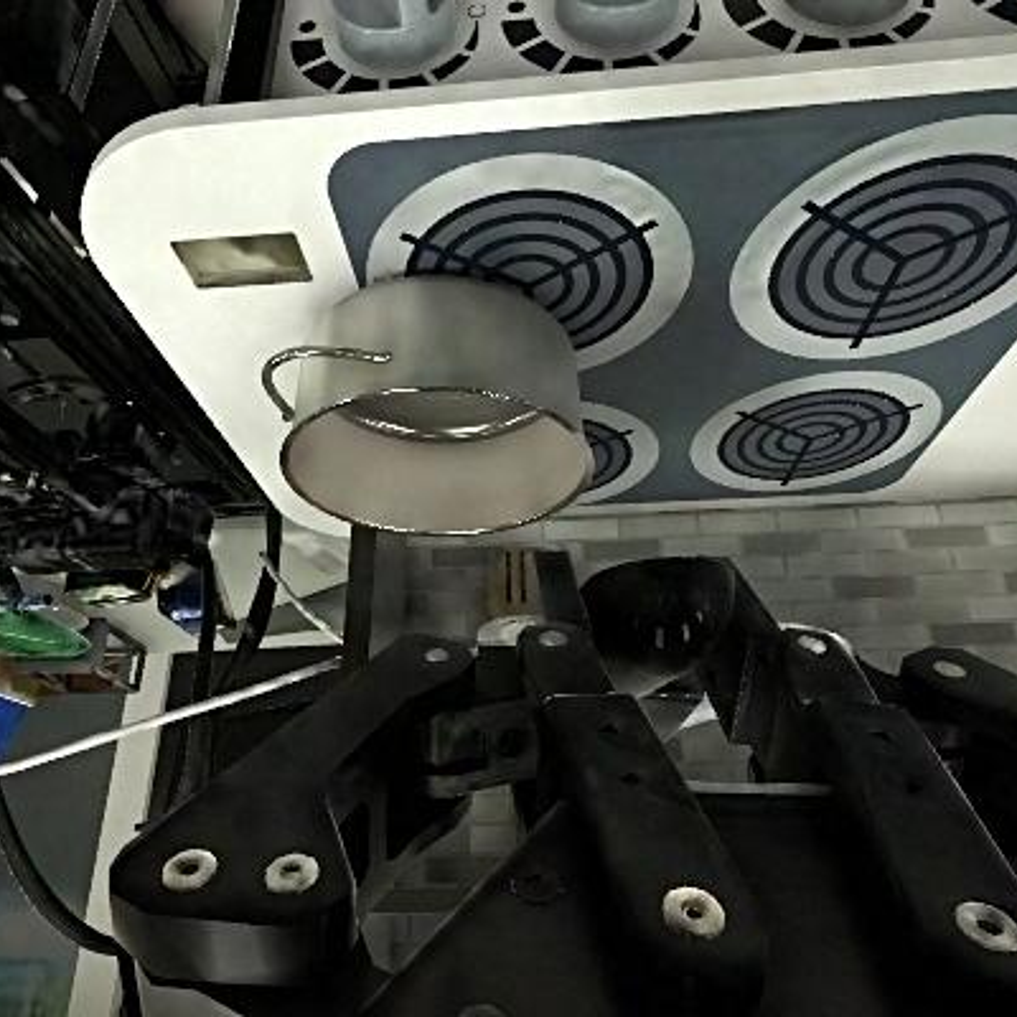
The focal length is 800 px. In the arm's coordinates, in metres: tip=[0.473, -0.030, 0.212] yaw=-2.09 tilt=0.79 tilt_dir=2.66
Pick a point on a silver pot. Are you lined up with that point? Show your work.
Silver pot: at (471, 362)
Where the gripper would land if it went straight down: (582, 120)
Offset right in the image ≈ -0.032 m
Offset up in the image ≈ -0.059 m
Image right, in the arm's axes = (cos(yaw), sin(yaw)) = (cos(-2.09), sin(-2.09)) = (-0.496, -0.868)
Image up, in the arm's axes = (-sin(yaw), cos(yaw)) = (0.868, -0.496)
Move = offset right × image right + offset up × image up = -0.032 × (-0.496, -0.868) + (-0.059) × (0.868, -0.496) = (-0.035, 0.057) m
Goal = tip + move = (0.473, -0.030) + (-0.035, 0.057) = (0.438, 0.027) m
Distance to move = √((-0.035)² + 0.057²) = 0.067 m
Lined up (within 0.02 m)? 0.067 ≥ 0.02, so no
